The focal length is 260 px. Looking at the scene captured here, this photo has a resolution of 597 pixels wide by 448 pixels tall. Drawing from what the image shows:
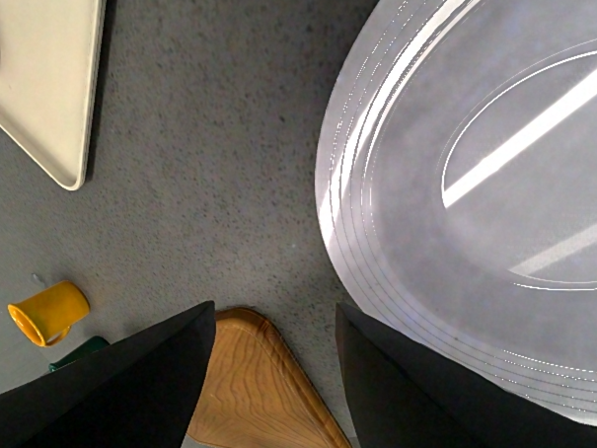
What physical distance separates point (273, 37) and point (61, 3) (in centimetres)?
18.7

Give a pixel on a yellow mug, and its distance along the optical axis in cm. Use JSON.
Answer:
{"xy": [43, 320], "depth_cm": 36.2}

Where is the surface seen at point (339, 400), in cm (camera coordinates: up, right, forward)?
(-17.2, 4.0, 25.5)

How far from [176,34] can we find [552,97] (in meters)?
0.211

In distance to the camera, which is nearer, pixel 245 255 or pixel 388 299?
pixel 388 299

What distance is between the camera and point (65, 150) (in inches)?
10.54

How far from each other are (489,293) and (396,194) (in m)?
0.078

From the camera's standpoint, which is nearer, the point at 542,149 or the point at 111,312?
the point at 542,149

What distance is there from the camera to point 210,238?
0.236 meters

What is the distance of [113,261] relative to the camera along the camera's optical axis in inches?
12.87

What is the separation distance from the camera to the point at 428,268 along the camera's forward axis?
0.150 meters

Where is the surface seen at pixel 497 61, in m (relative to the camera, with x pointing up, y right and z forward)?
(0.067, 0.082, 0.110)

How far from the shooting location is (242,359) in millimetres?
266

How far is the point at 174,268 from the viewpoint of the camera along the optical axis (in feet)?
0.916

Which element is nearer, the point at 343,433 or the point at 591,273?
the point at 591,273

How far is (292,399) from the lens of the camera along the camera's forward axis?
257mm

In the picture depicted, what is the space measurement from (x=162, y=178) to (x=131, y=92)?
7.1 centimetres

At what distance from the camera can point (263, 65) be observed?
0.513ft
